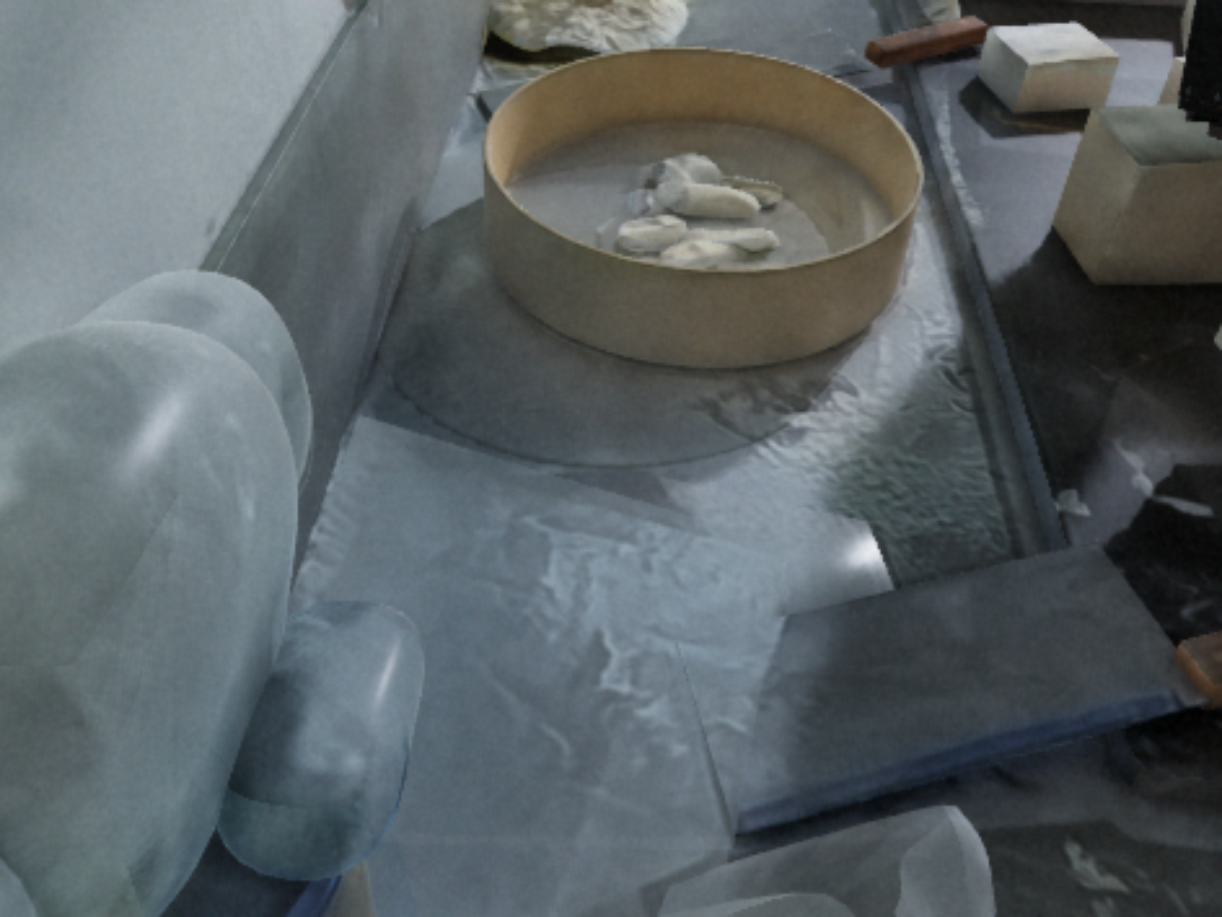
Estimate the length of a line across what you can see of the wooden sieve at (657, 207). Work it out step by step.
Real span ≈ 30.5 cm
Edges: (484, 207), (916, 207)
Span in the image = 916 - 484 = 432 px
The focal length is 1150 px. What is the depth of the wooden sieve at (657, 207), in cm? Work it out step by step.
Distance = focal length × real span / span in the image = 1150 × 30.5 / 432 = 81.2 cm
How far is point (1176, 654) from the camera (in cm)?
51.8
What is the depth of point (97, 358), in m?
0.251
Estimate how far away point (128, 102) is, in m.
0.384
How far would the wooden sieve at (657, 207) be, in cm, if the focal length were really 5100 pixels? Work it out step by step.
Distance = focal length × real span / span in the image = 5100 × 30.5 / 432 = 360.1 cm
